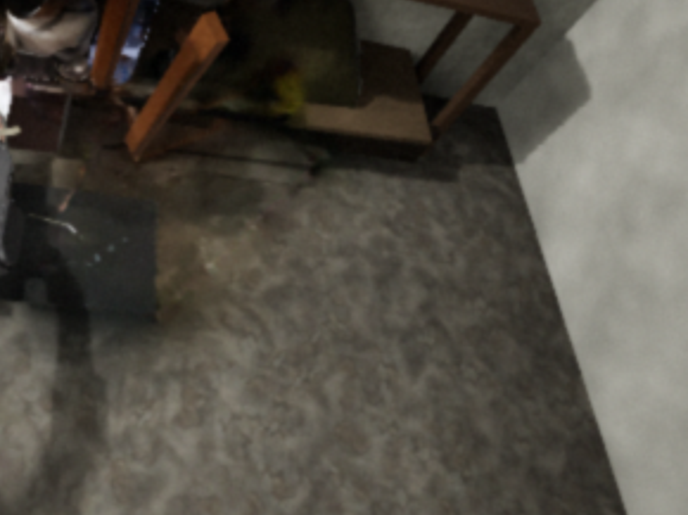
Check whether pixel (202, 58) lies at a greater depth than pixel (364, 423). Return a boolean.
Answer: False
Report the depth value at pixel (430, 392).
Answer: 2.65 m.
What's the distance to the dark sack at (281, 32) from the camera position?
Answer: 2.48 m.
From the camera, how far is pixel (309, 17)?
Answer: 2.49 m.
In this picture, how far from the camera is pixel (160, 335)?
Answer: 2.30 m.
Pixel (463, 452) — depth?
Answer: 2.60 m.
